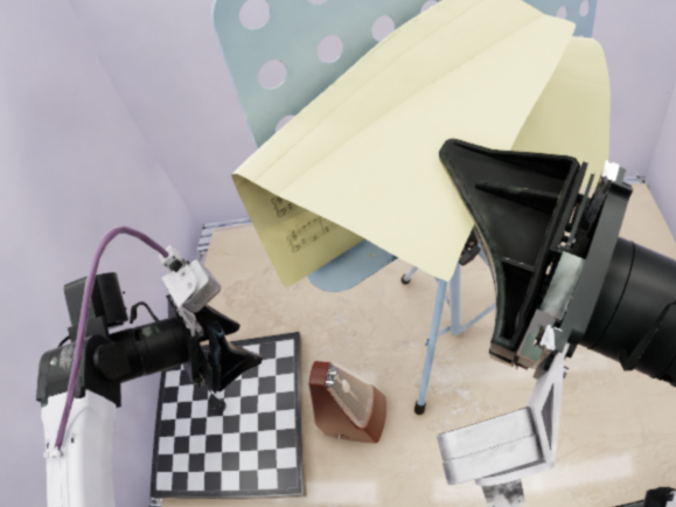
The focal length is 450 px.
Looking at this photo, what's the depth of the yellow sheet music at x=320, y=166 (inches)? A rough figure will do.
The camera is 11 in from the yellow sheet music at x=320, y=166.

At what distance from the camera does the spot at pixel x=551, y=347 appear (inches)? A rough figure will do.
That's 6 in.

Quick one: depth of the brown wooden metronome at x=335, y=425 (inches)? A rough figure will do.
I'd say 27 in.

Please tell me whether the spot at pixel x=426, y=494 or the spot at pixel x=480, y=153 is farther from the camera.
The spot at pixel x=426, y=494 is farther.

How far are the yellow sheet music at x=320, y=166 and the brown wooden metronome at x=335, y=425 from each other (inches)? A rough figure will do.
Roughly 21 in in a straight line.

20 in: is the spot at pixel x=95, y=448 farther than that from the camera?
no

